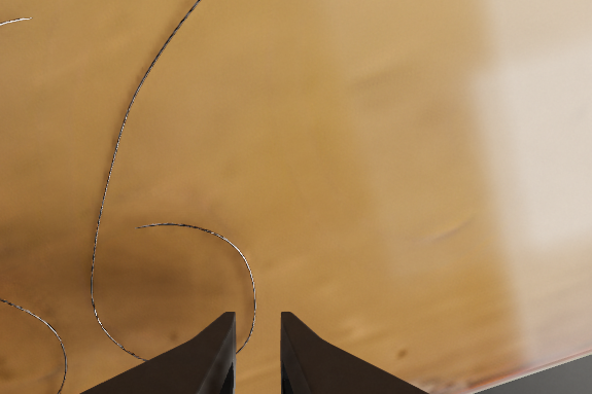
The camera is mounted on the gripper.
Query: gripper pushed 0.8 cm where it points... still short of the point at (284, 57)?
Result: yep
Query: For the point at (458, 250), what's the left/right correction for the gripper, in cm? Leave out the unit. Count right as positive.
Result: +5.8
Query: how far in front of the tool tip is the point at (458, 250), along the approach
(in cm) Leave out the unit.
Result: 1.9
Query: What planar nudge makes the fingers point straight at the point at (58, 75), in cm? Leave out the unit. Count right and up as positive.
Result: (-5.2, +6.6)
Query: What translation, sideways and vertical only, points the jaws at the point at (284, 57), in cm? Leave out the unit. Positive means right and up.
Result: (+0.7, +7.1)
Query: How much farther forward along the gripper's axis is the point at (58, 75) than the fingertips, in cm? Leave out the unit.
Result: 1.9
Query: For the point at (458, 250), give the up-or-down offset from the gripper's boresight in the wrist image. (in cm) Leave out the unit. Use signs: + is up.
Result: +1.5
